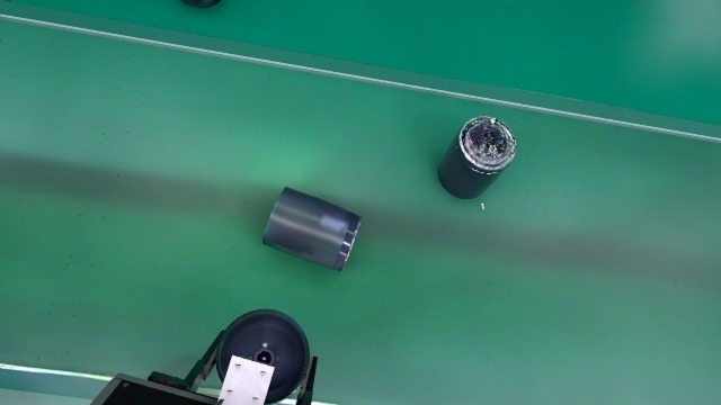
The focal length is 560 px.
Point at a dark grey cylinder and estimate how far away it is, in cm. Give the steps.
Pixel: (317, 234)
Edge pixels: (270, 214), (352, 244)
Size in pixels = √((352 − 270)² + (244 − 214)²) = 87 px
Actual size ≈ 9.1 cm
Distance from the camera = focal length × actual size / size in pixels = 560 × 9.1 / 87 = 58.6 cm
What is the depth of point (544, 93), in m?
0.751
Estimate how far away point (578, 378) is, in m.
0.640
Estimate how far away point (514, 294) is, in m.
0.663
